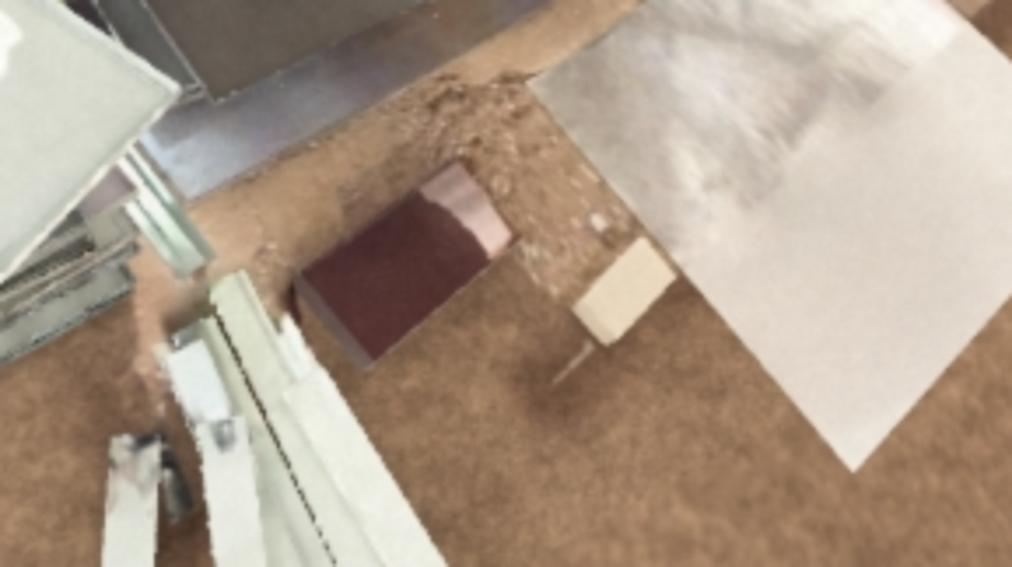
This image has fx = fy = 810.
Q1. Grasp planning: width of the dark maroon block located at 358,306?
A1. 0.7 ft

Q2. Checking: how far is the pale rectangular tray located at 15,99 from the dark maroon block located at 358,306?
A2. 2.2 ft

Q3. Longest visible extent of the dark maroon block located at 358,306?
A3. 1.4 ft

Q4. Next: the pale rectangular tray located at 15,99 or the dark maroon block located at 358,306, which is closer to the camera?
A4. the pale rectangular tray

